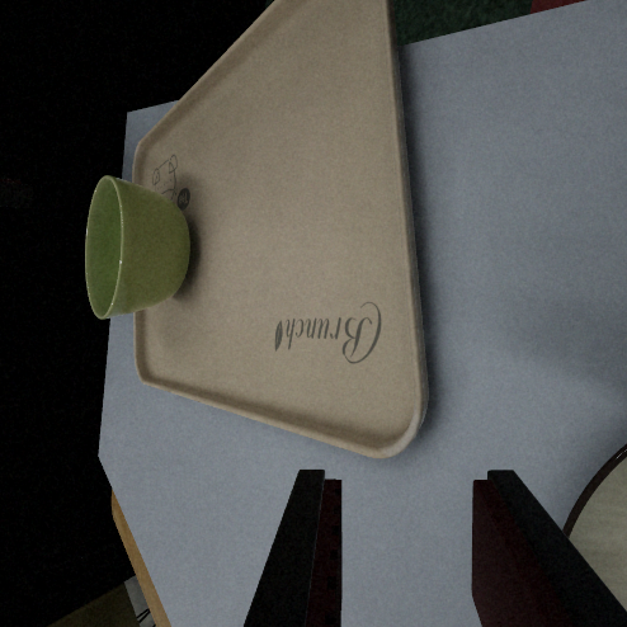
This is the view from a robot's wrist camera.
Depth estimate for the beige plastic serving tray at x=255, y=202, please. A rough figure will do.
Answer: The beige plastic serving tray at x=255, y=202 sits about 27 cm away.
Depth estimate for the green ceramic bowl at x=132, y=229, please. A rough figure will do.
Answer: The green ceramic bowl at x=132, y=229 sits about 30 cm away.
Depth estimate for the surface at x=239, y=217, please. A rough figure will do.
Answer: The surface at x=239, y=217 sits about 29 cm away.
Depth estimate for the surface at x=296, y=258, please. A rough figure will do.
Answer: The surface at x=296, y=258 sits about 24 cm away.
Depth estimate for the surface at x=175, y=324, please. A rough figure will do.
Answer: The surface at x=175, y=324 sits about 39 cm away.
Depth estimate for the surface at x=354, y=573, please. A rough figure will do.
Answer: The surface at x=354, y=573 sits about 22 cm away.
